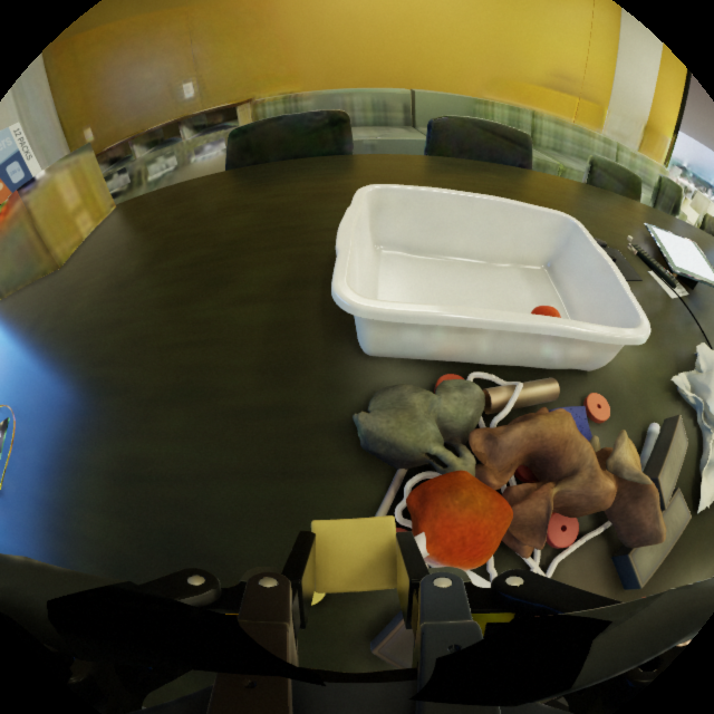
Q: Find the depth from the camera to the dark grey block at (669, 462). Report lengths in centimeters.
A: 18.9cm.
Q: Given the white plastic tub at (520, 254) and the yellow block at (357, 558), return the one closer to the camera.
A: The yellow block.
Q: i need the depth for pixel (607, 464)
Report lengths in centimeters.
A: 18.6cm.
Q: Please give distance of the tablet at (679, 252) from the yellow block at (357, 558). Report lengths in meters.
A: 1.054m.
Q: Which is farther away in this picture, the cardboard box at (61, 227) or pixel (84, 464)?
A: The cardboard box at (61, 227).
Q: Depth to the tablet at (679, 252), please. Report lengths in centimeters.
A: 46.4cm.
